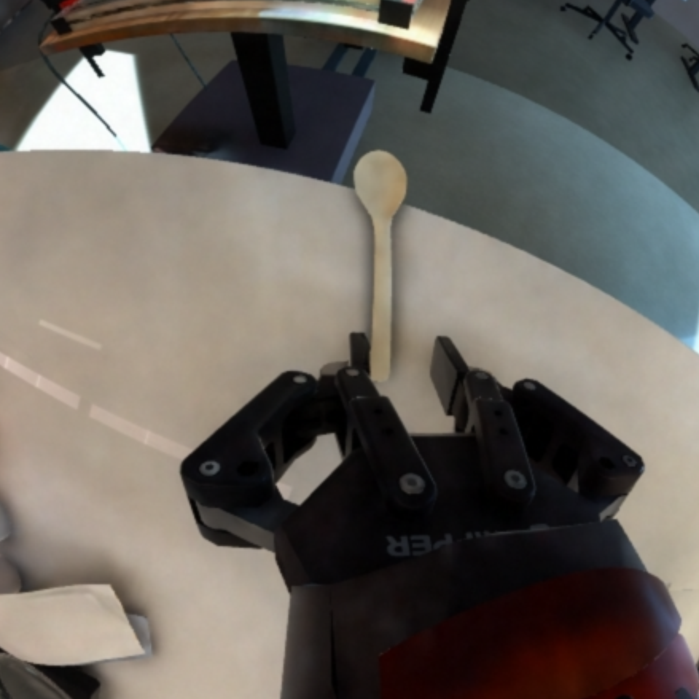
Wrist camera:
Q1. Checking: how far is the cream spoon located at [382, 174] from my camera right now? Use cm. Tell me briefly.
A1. The estimated depth of the cream spoon located at [382, 174] from the camera is 22.0 cm.

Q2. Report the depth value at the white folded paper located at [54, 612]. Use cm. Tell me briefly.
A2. The white folded paper located at [54, 612] appears at a camera distance of 13.0 cm.

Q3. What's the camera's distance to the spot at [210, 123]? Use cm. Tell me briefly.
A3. The estimated depth of the spot at [210, 123] from the camera is 87.1 cm.

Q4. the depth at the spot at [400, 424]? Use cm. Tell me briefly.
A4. The estimated depth of the spot at [400, 424] from the camera is 9.4 cm.

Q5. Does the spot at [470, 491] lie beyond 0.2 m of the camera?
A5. no

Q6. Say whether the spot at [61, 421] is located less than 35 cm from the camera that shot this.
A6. yes

